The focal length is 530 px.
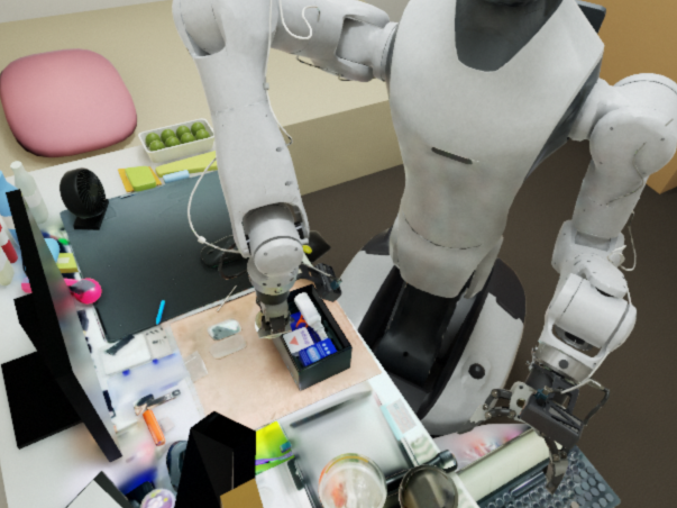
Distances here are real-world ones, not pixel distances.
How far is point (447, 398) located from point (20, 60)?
2.037 metres

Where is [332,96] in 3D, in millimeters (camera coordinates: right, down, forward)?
(-24, -689, 2332)

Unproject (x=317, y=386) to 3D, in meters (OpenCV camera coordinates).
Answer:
(-0.041, 0.259, 1.044)

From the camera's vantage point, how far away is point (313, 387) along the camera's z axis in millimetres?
1042

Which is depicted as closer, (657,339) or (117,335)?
(117,335)

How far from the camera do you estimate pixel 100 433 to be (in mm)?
826

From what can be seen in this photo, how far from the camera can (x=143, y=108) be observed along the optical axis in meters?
2.158

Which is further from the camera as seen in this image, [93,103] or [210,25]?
[93,103]

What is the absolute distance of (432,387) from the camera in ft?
5.715

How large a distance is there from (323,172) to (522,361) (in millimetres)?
1188

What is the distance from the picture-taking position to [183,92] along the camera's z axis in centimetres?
225.4

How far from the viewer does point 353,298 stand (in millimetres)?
1668

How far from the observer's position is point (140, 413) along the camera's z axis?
0.983 m

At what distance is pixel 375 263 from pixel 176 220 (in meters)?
0.702

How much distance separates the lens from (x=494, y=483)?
111.6 centimetres

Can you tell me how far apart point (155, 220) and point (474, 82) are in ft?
2.797

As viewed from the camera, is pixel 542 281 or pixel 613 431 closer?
pixel 613 431

